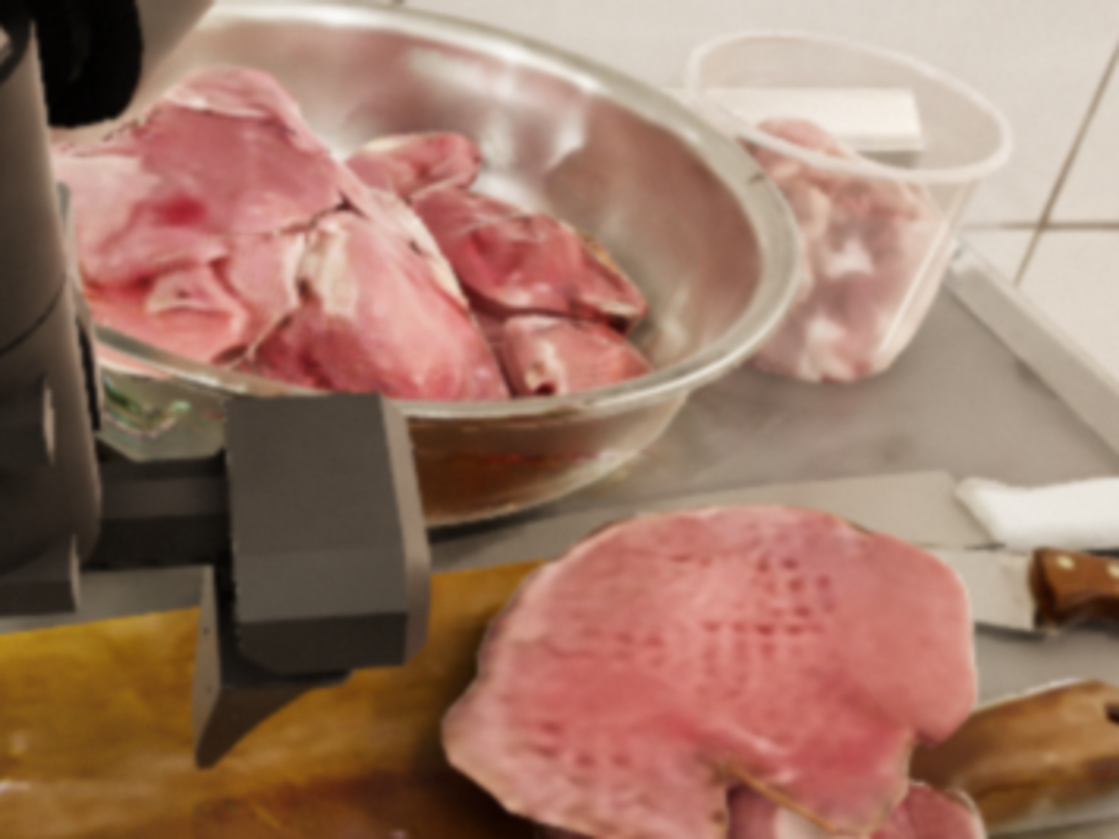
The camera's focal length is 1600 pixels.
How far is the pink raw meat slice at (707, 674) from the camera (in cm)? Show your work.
Actual size: about 12.4 cm
Opposite edges: (516, 593), (907, 760)
Apparent size = sqrt((907 - 516)^2 + (760 - 593)^2) = 425 px
Distance from the camera = focal length * actual size / apparent size = 1600 * 12.4 / 425 = 46.7 cm
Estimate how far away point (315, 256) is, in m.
0.540
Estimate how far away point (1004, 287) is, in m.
0.809
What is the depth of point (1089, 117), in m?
0.937
